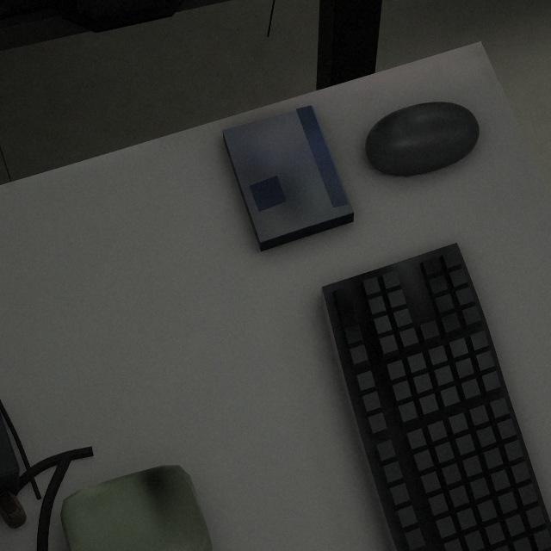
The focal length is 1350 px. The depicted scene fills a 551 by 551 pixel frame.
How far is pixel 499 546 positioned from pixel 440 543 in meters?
0.042

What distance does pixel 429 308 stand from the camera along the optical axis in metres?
1.027

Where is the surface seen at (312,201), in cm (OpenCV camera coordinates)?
(3.0, -5.8, 107.2)

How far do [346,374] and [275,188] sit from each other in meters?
0.176

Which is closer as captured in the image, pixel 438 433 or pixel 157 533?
pixel 157 533

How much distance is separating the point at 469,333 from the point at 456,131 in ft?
0.580

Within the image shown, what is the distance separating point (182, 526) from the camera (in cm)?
89.7

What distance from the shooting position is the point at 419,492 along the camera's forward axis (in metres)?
0.949

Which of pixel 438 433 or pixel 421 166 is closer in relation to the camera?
pixel 438 433

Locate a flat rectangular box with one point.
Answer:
(265, 160)

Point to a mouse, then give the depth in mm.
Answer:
[424, 137], 1085 mm

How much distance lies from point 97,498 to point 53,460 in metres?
0.085

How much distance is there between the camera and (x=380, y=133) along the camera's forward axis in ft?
3.574

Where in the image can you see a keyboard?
[409, 312]

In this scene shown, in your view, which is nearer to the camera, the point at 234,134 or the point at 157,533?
the point at 157,533

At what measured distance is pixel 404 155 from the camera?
1084 millimetres

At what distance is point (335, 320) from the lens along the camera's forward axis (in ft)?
3.318

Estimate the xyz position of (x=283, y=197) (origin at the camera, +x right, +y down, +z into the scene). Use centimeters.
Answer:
(0.6, -6.2, 107.4)

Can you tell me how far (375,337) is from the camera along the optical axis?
3.304ft

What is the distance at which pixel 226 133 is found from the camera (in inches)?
43.53
